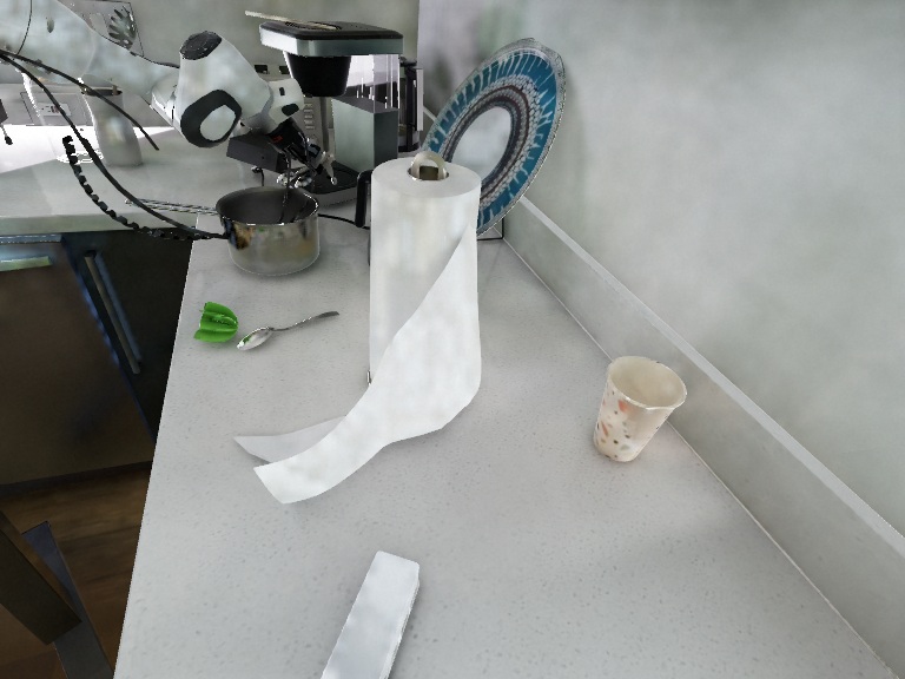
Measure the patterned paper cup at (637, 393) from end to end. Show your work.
Physical size ≈ 12.8 cm
Endpoints: (594, 443), (662, 364)
Apparent size = √((662 - 594)² + (443 - 364)²) = 104 px
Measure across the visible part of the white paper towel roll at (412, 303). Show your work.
Physical size ≈ 33.8 cm
Endpoints: (310, 497), (479, 178)
Apparent size = √((479 - 310)² + (497 - 178)²) = 361 px
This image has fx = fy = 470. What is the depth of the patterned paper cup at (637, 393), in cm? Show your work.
Depth = focal length × physical size / apparent size = 470 × 12.8 / 104 = 57.8 cm
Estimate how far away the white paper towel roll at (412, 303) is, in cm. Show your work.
Depth = focal length × physical size / apparent size = 470 × 33.8 / 361 = 44.0 cm
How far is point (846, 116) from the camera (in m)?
0.417
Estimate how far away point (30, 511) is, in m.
1.380
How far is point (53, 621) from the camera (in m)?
0.989
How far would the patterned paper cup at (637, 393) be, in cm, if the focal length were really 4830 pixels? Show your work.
Depth = focal length × physical size / apparent size = 4830 × 12.8 / 104 = 594.5 cm
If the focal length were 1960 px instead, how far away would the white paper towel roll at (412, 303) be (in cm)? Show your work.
Depth = focal length × physical size / apparent size = 1960 × 33.8 / 361 = 183.5 cm
